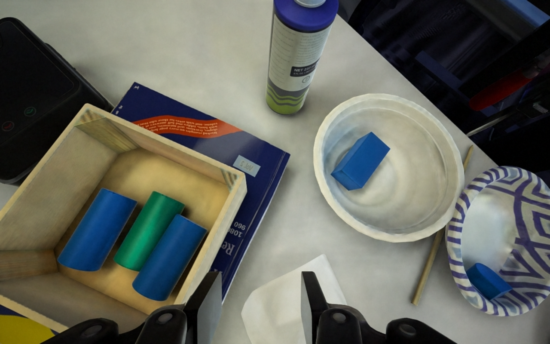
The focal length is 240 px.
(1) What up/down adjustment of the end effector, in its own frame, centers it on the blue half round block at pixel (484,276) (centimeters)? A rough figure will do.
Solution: 5cm down
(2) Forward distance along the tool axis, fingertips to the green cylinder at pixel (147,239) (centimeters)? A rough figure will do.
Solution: around 7cm
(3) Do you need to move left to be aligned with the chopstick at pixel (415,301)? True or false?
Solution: false
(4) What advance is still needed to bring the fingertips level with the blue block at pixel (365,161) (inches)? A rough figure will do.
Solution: around 5in
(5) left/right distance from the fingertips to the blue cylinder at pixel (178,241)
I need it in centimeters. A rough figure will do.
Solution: 7cm to the left
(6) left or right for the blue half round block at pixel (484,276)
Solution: right
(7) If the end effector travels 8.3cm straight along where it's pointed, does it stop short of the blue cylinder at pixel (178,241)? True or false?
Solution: false
